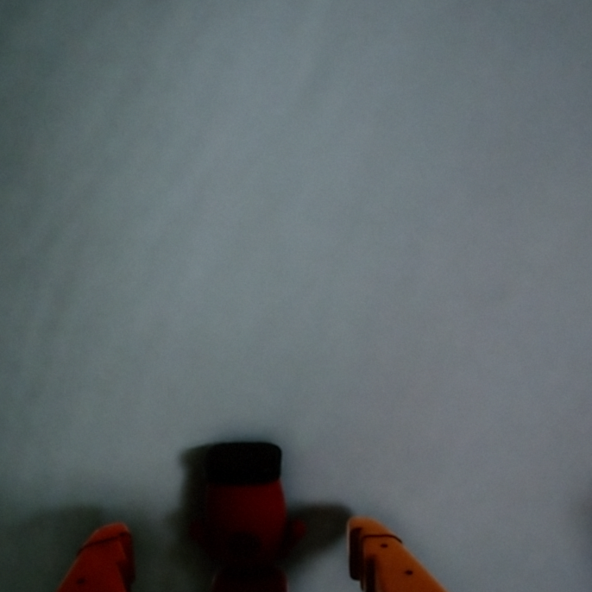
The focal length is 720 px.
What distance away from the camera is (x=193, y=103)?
0.134 metres

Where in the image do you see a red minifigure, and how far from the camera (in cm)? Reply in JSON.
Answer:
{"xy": [251, 482], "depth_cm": 15.0}

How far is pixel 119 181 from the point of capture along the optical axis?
14.1cm

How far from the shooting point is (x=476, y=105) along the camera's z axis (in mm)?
132

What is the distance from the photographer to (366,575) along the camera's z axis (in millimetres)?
142

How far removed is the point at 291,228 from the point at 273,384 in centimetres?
3.5

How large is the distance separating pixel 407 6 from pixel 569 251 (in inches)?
2.21

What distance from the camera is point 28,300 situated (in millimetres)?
151

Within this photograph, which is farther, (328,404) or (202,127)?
(328,404)

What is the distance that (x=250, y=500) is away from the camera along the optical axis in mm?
152

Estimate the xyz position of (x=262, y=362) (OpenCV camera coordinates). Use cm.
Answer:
(-0.7, 1.4, 15.4)

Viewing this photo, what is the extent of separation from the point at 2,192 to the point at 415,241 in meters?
0.082

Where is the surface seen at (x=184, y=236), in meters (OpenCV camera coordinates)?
(-0.022, -0.012, 0.144)

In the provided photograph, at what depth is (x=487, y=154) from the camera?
0.444 ft

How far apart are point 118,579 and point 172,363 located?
1.72 inches

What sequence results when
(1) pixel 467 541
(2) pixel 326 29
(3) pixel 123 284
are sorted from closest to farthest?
(2) pixel 326 29 → (3) pixel 123 284 → (1) pixel 467 541

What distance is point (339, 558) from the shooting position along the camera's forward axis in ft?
0.566
